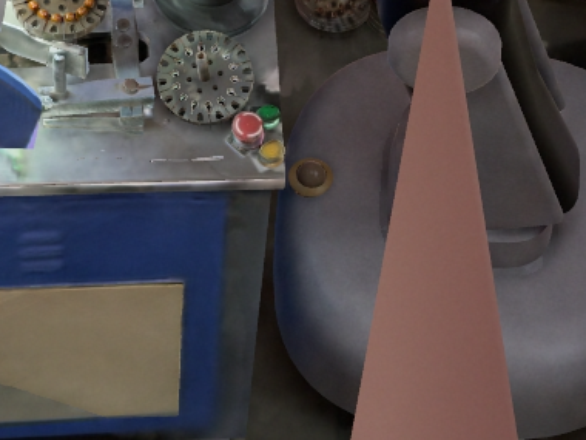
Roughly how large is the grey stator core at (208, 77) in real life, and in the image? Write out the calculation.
True span ~ 11.8 cm
Edge pixels: (157, 77), (252, 77)
Span in the image = 252 - 157 = 95 px
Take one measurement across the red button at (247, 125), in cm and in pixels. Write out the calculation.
True span ~ 4.9 cm
Edge pixels: (247, 111), (247, 151)
Span in the image = 151 - 111 = 40 px
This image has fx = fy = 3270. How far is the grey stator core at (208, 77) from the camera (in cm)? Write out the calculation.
Depth = focal length * true span / span in the image = 3270 * 11.8 / 95 = 406.2 cm
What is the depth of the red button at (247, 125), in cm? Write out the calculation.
Depth = focal length * true span / span in the image = 3270 * 4.9 / 40 = 400.6 cm
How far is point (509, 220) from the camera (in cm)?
445.3
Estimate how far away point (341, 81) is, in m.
4.700
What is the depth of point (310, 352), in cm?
455.7
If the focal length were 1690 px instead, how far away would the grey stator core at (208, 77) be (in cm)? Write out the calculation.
Depth = focal length * true span / span in the image = 1690 * 11.8 / 95 = 209.9 cm
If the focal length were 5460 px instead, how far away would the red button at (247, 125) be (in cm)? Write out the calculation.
Depth = focal length * true span / span in the image = 5460 * 4.9 / 40 = 668.9 cm
